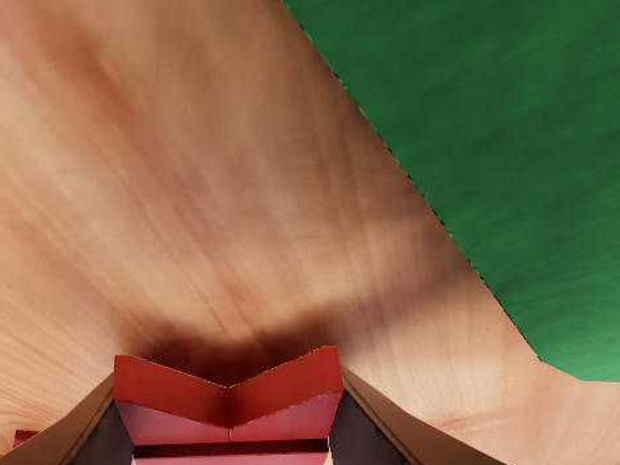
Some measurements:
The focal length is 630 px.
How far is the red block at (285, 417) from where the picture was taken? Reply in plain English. 12.7 centimeters.
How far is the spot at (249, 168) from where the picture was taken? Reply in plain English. 9.1 centimeters.
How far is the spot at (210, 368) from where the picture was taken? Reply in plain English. 14.5 centimeters.
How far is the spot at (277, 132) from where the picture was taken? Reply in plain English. 8.7 centimeters.
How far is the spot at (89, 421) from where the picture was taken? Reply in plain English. 9.8 centimeters.
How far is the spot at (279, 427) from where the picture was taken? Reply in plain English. 13.2 centimeters.
